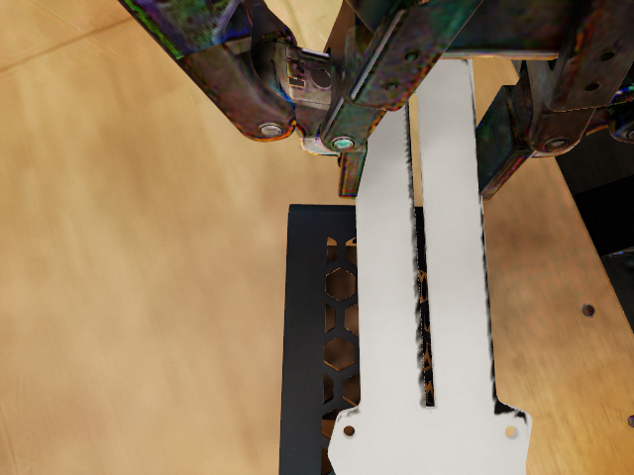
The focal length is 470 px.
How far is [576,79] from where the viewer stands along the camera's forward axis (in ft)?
0.292

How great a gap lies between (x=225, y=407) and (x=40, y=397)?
5.36 inches

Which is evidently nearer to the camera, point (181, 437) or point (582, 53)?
point (582, 53)

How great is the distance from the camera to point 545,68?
0.331 feet

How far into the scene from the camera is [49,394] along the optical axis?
0.344 m

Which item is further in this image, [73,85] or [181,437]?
[73,85]

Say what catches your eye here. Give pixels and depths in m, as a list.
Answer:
- black box (305,435): 0.204 m
- white bracket (454,195): 0.157 m

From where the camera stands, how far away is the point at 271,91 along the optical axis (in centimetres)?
10.6

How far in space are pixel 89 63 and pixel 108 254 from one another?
0.503 feet

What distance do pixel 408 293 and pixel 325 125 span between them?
6.5 centimetres

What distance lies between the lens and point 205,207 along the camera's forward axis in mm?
356

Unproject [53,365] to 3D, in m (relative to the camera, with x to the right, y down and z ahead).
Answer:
(-0.193, 0.094, 0.346)

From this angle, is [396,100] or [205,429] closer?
[396,100]

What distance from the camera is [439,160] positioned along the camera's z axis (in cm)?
15.8

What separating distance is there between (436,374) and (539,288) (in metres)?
0.226

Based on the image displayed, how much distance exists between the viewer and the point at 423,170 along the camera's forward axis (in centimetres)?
15.8

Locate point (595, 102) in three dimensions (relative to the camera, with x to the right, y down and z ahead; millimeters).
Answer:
(57, -27, 96)

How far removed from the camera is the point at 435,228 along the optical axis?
0.155 m
